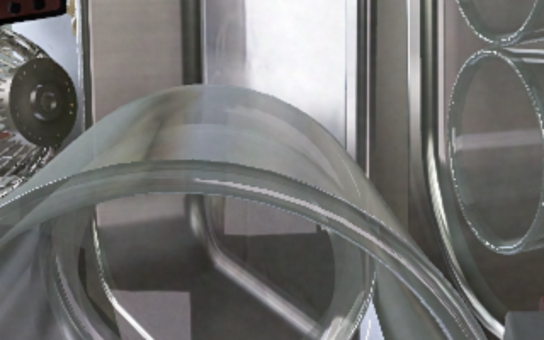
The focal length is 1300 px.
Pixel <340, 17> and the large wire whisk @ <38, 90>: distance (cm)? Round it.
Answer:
~64 centimeters
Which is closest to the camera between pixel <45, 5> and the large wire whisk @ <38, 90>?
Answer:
pixel <45, 5>
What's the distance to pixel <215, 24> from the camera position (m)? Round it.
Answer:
~0.68 meters
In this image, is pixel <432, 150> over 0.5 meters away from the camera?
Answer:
no
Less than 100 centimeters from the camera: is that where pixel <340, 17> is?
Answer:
yes
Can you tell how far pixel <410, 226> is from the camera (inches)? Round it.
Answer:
~15 inches
